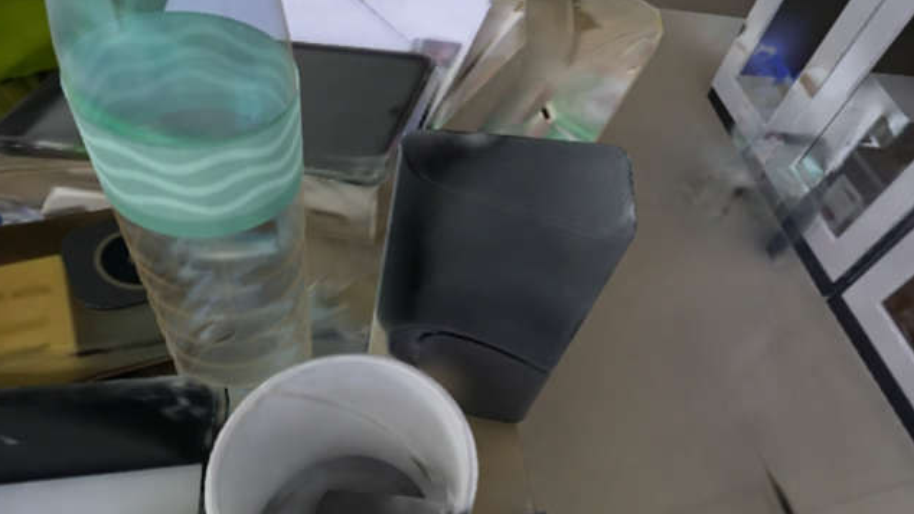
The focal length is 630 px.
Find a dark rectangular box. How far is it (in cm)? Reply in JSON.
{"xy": [479, 229], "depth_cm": 21.5}
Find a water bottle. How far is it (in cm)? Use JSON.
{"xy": [216, 45], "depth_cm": 13.6}
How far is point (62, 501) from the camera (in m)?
0.25
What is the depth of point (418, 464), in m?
0.27
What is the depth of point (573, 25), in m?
0.58
